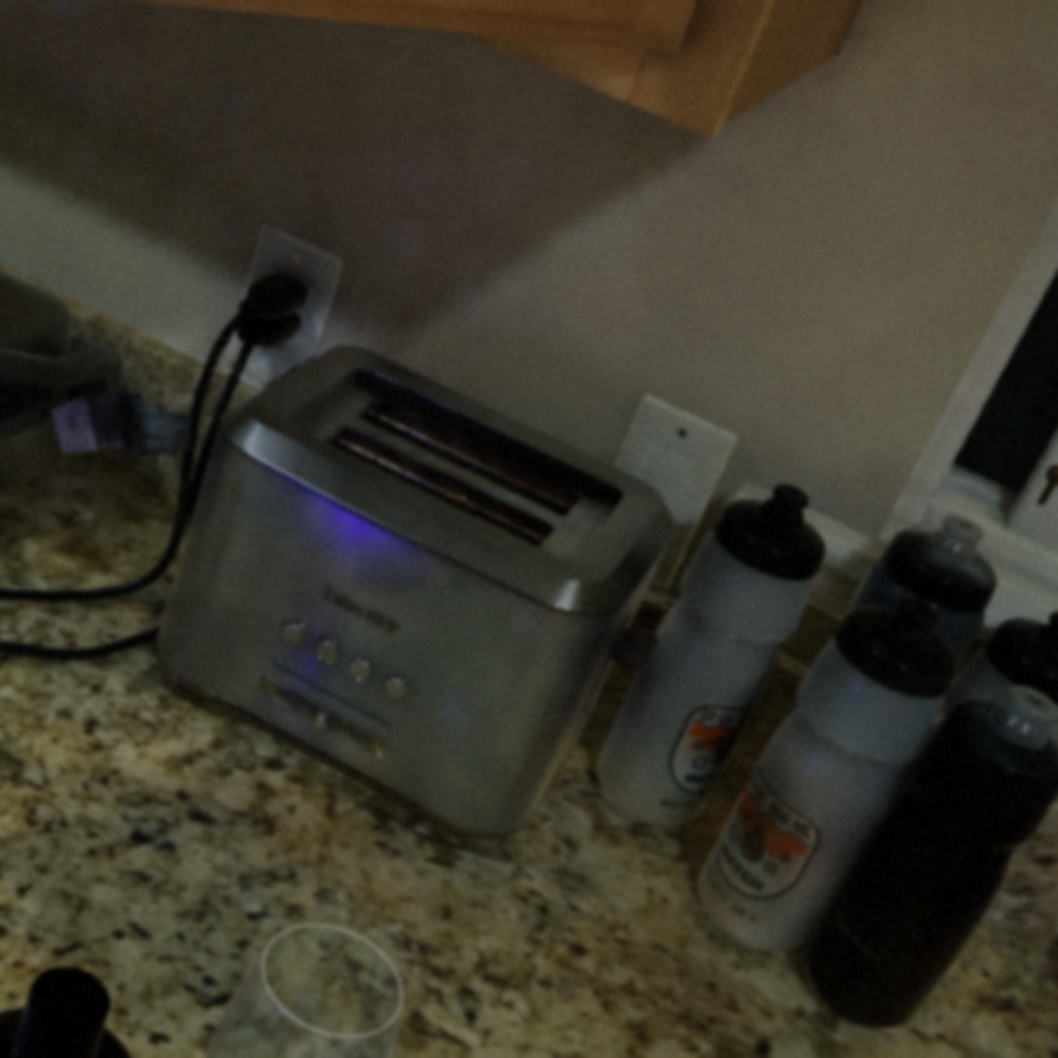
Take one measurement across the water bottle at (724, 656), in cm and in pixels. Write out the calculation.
Physical size ≈ 7.4 cm
Opposite edges: (659, 624), (768, 679)
Apparent size = √((768 − 659)² + (679 − 624)²) = 122 px
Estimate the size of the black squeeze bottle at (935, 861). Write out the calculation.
Physical size ≈ 22.4 cm
Opposite edges: (839, 1016), (1041, 693)
Apparent size = √((1041 − 839)² + (1016 − 693)²) = 381 px
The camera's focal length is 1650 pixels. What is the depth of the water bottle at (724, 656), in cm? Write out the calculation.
Distance = focal length × physical size ÷ apparent size = 1650 × 7.4 ÷ 122 = 100.1 cm
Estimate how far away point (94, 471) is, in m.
1.259
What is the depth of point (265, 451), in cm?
95.2
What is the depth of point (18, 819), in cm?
91.9
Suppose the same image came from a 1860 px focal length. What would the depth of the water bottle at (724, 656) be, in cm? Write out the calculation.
Distance = focal length × physical size ÷ apparent size = 1860 × 7.4 ÷ 122 = 112.8 cm
